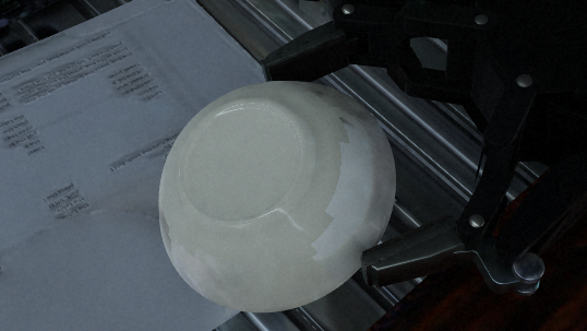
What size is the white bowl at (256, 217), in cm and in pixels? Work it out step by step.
True size ~ 8.9 cm
Opposite edges: (159, 196), (394, 196)
Apparent size = 394 - 159 = 235 px
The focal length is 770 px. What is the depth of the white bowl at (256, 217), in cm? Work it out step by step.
Distance from the camera = focal length * true size / apparent size = 770 * 8.9 / 235 = 29.2 cm
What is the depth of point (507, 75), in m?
0.281
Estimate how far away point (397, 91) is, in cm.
46.6
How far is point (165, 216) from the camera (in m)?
0.298
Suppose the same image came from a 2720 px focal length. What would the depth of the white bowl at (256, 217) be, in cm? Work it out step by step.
Distance from the camera = focal length * true size / apparent size = 2720 * 8.9 / 235 = 103.0 cm
